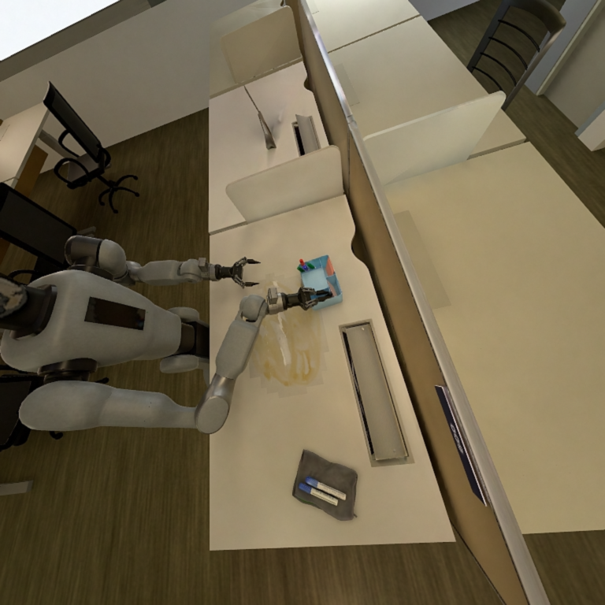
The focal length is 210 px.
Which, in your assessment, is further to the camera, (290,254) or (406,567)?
(406,567)

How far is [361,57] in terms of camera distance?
4.844ft

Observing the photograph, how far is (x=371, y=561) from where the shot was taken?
3.932ft

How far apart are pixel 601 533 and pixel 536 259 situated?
4.918 ft

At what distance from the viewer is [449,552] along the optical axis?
45.06 inches

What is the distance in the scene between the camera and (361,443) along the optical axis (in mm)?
732

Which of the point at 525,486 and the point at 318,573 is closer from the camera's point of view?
the point at 525,486

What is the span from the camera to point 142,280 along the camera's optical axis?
909 millimetres

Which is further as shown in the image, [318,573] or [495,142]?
[318,573]

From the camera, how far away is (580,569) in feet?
3.39

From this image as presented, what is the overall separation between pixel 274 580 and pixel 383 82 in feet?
10.50

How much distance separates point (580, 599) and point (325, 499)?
60.34 inches

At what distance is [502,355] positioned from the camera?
2.407 ft

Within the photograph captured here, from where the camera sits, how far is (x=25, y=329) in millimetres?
478

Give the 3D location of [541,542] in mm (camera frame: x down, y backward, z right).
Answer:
(1261, -1087, 1257)

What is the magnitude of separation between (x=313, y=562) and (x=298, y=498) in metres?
1.06

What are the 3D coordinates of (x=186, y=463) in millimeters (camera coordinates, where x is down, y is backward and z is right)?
(1250, -1604, -902)

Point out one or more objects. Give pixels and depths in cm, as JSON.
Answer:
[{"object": "grey cleaning cloth", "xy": [317, 467], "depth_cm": 73.1}, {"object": "cable hatch lid", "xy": [361, 341], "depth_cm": 84.0}, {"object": "navy number plate", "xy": [451, 421], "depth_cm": 46.8}]
